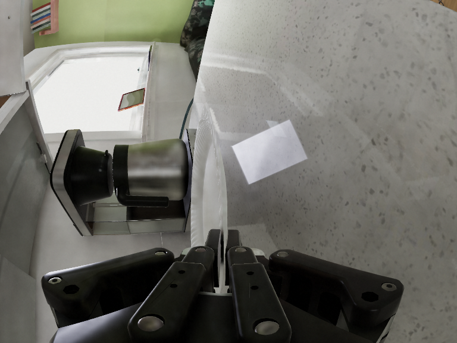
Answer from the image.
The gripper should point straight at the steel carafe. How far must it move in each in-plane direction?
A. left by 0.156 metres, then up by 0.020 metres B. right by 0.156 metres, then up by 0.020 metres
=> A. left by 0.156 metres, then up by 0.020 metres
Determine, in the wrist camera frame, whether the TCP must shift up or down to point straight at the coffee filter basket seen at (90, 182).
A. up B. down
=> A. up
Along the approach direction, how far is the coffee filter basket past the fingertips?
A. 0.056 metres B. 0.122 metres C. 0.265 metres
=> C. 0.265 metres
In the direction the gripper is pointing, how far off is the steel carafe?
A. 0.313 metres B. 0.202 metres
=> A. 0.313 metres
